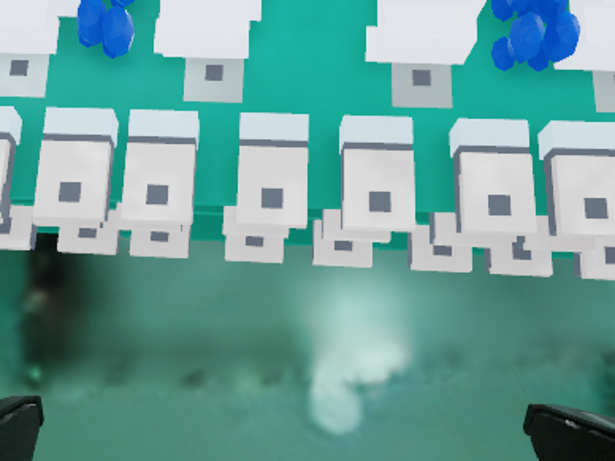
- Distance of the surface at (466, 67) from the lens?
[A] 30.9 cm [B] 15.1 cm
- [B] 15.1 cm
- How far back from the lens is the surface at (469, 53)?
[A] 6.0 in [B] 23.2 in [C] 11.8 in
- [A] 6.0 in
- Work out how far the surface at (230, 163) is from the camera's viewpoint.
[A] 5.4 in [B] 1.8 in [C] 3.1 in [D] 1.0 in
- [A] 5.4 in
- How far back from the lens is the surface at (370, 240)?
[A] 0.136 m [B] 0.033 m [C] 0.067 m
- [A] 0.136 m
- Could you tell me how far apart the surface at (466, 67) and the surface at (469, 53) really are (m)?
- 0.004 m
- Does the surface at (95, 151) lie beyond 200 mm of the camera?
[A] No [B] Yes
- [A] No
